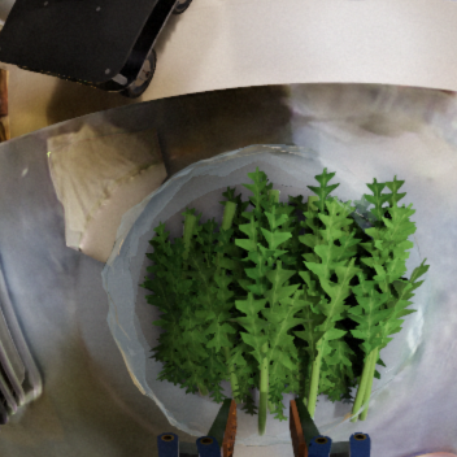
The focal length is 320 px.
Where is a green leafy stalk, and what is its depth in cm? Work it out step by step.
Pixel: (261, 256)
Endpoints: (237, 299), (307, 306)
Span in the image = sqrt((307 - 237)**2 + (306 - 299)**2) = 70 px
True span ~ 5.1 cm
Distance from the camera = focal length * true span / span in the image = 320 * 5.1 / 70 = 23.3 cm
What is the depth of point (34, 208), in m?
0.24
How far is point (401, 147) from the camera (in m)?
0.23
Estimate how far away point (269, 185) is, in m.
0.23
